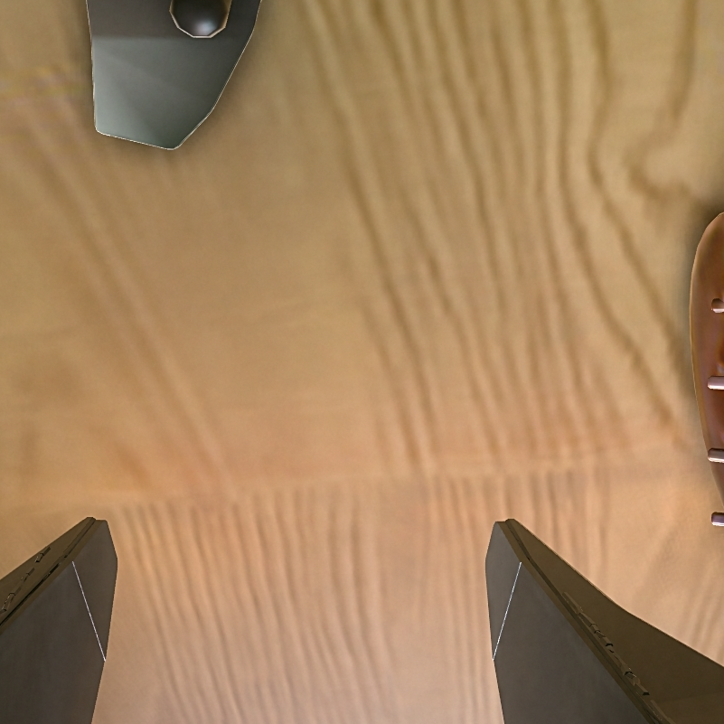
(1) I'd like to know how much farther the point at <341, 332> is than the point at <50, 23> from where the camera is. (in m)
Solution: 0.039 m.
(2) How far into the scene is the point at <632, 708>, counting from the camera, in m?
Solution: 0.088 m.
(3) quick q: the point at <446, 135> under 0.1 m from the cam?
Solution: Nope.
